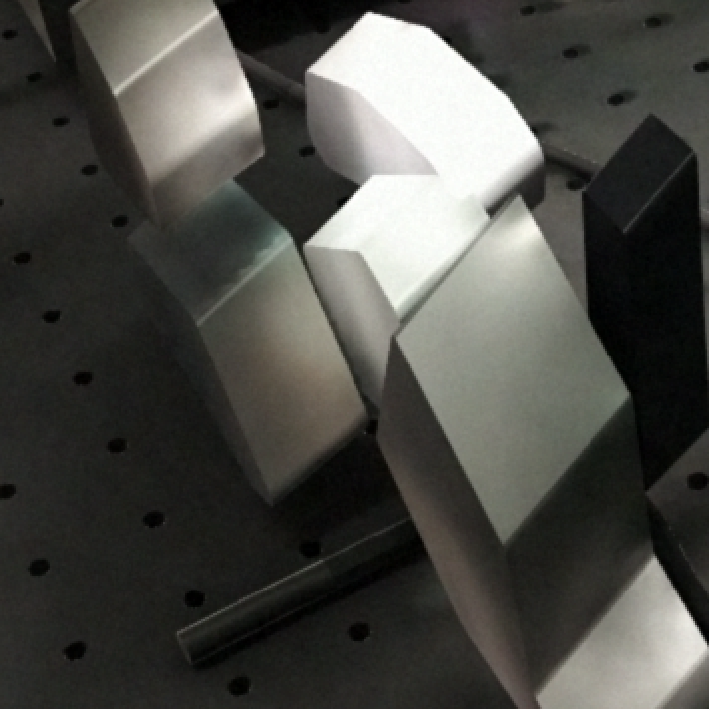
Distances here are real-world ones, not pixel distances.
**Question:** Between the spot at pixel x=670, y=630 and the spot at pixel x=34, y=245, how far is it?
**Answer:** 250 mm

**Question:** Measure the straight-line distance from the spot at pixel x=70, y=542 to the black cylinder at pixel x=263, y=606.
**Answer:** 62 mm

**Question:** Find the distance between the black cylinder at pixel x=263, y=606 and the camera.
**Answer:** 467 mm

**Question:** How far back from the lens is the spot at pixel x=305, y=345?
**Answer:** 478 mm

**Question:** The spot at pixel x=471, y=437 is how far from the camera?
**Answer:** 407 mm

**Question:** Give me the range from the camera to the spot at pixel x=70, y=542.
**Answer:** 503 mm

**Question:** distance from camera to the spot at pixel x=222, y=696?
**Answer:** 460 mm

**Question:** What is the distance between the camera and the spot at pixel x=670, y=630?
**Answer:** 425 mm

